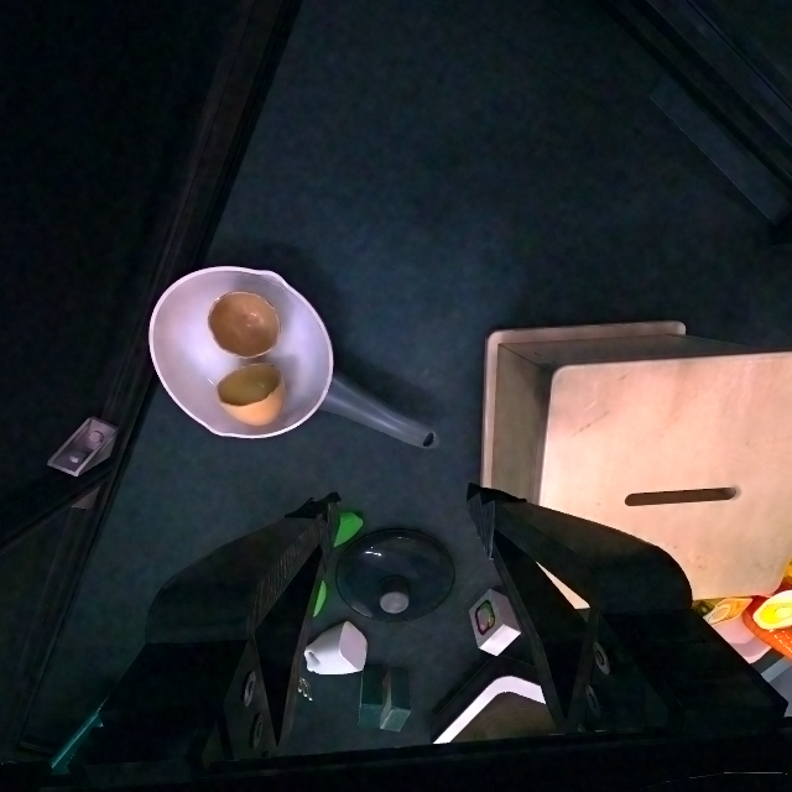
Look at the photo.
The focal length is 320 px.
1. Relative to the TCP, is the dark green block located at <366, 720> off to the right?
No
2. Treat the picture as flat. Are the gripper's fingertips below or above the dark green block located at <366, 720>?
Above
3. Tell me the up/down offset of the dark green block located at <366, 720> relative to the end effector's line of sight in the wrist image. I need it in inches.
Down 13.1 in
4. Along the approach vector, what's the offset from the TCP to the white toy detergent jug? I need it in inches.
Around 3.7 in
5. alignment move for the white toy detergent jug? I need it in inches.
Left 1.9 in; down 9.7 in
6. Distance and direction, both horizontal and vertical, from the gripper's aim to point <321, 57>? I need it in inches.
Left 1.6 in; up 8.6 in
